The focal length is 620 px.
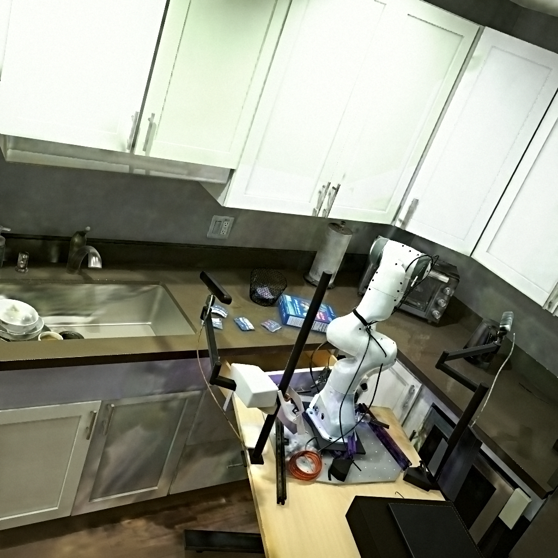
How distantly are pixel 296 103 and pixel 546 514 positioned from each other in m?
1.711

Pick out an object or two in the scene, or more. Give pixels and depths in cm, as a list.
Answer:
- corner cabinet door (494,132): 267.2 cm
- white headset casing (245,378): 185.3 cm

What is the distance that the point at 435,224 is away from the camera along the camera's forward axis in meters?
2.872

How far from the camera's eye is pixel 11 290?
2301mm

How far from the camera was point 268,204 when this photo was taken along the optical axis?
2.477m

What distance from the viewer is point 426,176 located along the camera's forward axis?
110.26 inches

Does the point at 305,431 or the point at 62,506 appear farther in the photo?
the point at 62,506

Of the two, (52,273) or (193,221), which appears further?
(193,221)

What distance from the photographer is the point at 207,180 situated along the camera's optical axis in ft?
7.582

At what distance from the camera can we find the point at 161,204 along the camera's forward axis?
8.551ft

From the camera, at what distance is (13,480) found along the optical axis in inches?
85.79

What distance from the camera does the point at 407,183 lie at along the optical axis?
2.818 metres

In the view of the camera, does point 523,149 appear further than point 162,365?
Yes

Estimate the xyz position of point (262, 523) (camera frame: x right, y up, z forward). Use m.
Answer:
(-0.047, -0.711, 1.794)

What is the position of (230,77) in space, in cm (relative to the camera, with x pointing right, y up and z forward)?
(-16.5, 68.9, 211.1)

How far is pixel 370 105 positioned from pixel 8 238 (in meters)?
1.490

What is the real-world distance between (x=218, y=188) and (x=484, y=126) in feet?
3.918

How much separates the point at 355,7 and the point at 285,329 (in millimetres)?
1277
